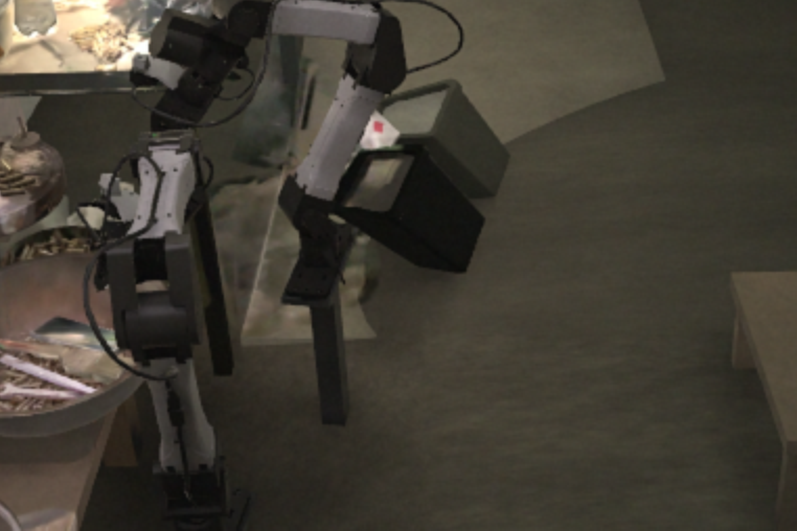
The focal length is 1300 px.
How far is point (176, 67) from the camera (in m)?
1.95
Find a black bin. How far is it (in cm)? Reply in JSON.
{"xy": [423, 224], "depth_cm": 240.9}
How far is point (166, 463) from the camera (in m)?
1.55
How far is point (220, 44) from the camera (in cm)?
187.1
